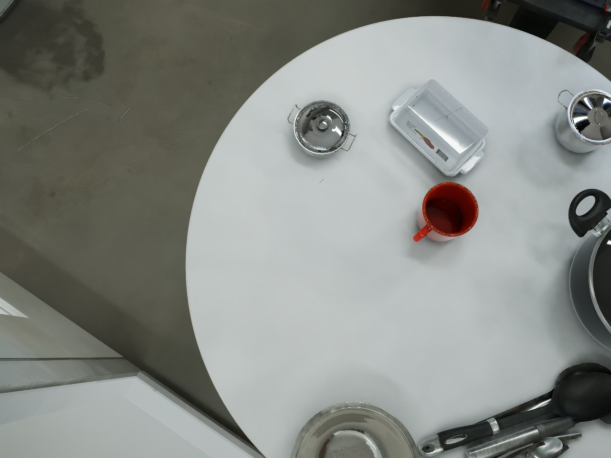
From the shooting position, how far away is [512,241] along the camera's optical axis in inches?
42.60

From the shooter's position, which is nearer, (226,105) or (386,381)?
(386,381)

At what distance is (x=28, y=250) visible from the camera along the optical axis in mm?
1793

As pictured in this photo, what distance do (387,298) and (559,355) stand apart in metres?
0.30

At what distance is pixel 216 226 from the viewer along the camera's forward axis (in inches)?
42.48

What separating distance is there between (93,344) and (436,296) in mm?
976

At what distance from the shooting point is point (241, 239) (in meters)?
1.07

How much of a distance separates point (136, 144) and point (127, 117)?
93mm

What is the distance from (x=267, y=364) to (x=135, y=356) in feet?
2.72

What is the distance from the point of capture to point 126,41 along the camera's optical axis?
1.93 m

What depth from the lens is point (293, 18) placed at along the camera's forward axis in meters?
1.96

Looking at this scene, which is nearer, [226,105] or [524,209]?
[524,209]

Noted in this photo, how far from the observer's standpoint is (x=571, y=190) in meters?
1.10

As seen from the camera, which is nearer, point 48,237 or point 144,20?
point 48,237

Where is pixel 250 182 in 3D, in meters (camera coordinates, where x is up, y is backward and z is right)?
(0.082, -1.096, -0.097)

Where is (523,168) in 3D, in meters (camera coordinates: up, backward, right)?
(0.109, -1.109, 0.391)

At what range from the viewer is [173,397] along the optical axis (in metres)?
1.67
